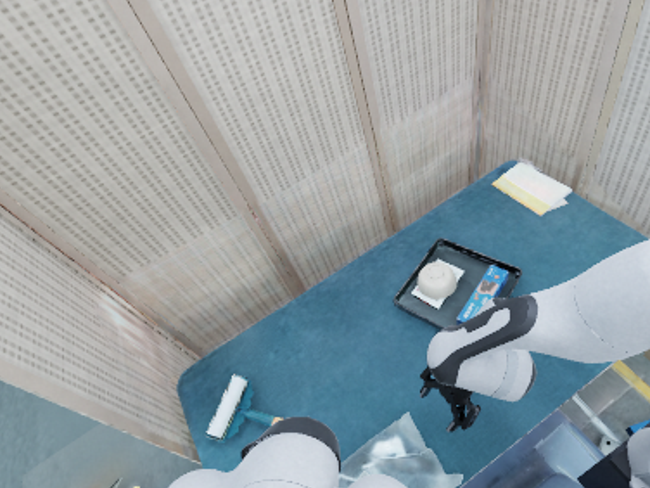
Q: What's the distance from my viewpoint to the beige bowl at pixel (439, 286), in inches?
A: 44.5 in.
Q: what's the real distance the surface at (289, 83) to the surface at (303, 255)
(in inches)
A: 26.3 in.
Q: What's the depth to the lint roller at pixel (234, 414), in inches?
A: 43.2 in.
